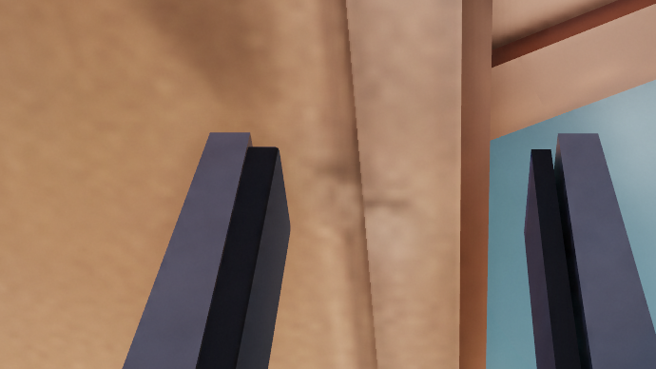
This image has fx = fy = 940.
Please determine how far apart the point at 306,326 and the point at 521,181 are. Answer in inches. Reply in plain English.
The real-world distance between the point at 306,326 and the point at 521,181 is approximately 2.8 inches.
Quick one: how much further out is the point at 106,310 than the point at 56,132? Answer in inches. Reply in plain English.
The depth offset of the point at 106,310 relative to the point at 56,132 is 0.9 inches.
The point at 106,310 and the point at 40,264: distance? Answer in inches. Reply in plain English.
The segment joining the point at 106,310 and the point at 40,264 has a length of 0.5 inches.
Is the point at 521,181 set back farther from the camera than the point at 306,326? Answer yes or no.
yes
